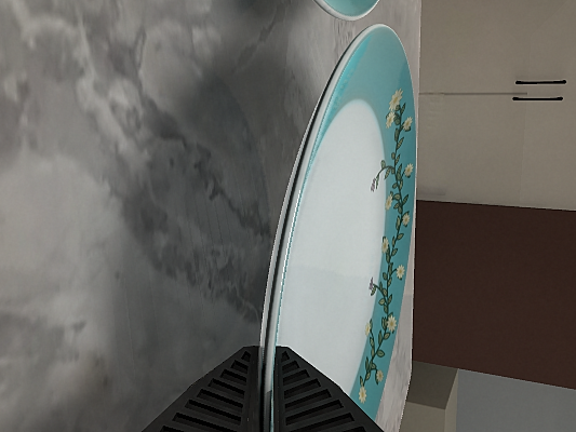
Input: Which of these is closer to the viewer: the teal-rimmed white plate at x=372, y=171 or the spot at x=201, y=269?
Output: spot at x=201, y=269
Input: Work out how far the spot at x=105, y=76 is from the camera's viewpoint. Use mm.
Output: 156
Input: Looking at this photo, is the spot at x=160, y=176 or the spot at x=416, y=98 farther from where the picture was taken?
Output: spot at x=416, y=98
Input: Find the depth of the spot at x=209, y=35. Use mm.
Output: 200
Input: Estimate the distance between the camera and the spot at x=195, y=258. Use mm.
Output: 203
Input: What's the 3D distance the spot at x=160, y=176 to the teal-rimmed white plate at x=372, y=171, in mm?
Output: 111
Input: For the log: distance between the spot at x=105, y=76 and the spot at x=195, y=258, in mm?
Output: 72
